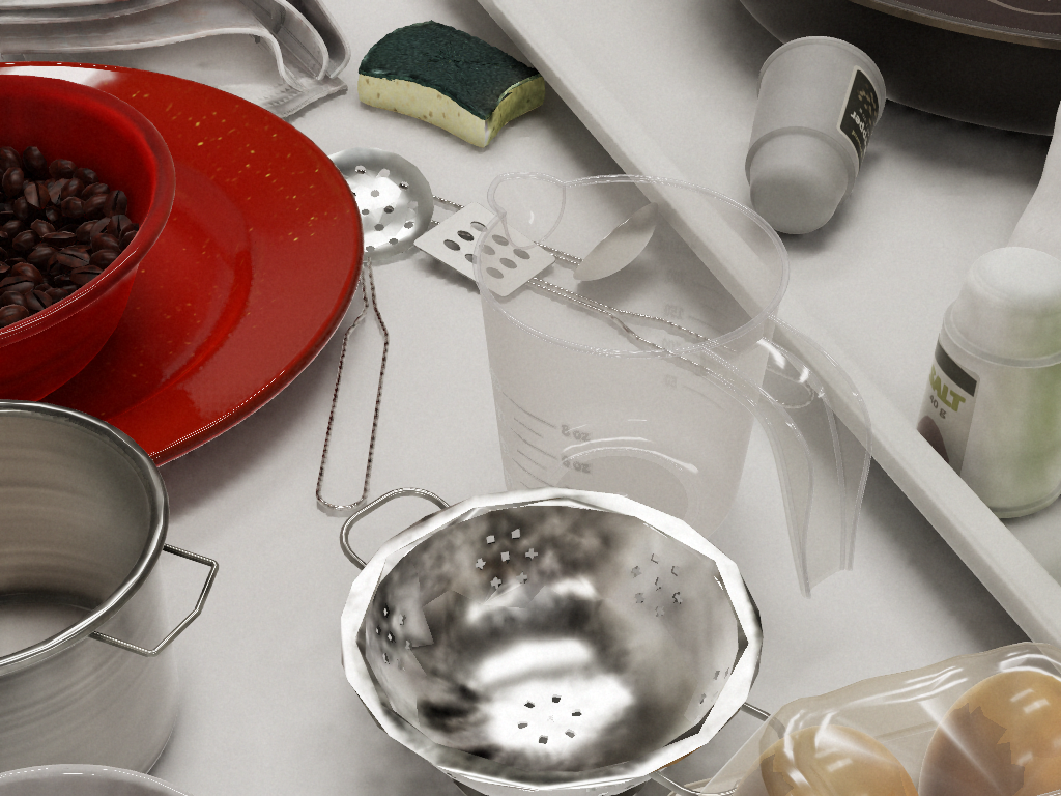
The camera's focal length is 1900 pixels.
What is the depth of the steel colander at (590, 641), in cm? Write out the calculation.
True span ≈ 10.0 cm
Edges: (341, 641), (762, 641)
Span in pixels = 762 - 341 = 421 px
Depth = focal length × true span / span in pixels = 1900 × 10.0 / 421 = 45.1 cm
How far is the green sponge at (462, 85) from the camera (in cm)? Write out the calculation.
True span ≈ 6.7 cm
Edges: (368, 49), (528, 110)
Span in pixels = √((528 - 368)² + (110 - 49)²) = 171 px
Depth = focal length × true span / span in pixels = 1900 × 6.7 / 171 = 74.4 cm
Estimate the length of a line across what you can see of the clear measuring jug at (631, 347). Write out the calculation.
True span ≈ 10.5 cm
Edges: (479, 293), (872, 434)
Span in pixels = √((872 - 479)² + (434 - 293)²) = 418 px
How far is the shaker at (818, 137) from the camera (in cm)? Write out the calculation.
True span ≈ 4.0 cm
Edges: (754, 116), (864, 153)
Span in pixels = √((864 - 754)² + (153 - 116)²) = 116 px
Depth = focal length × true span / span in pixels = 1900 × 4.0 / 116 = 65.5 cm
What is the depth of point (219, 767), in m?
0.473
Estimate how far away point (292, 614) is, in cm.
51.5
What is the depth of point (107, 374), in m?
0.593
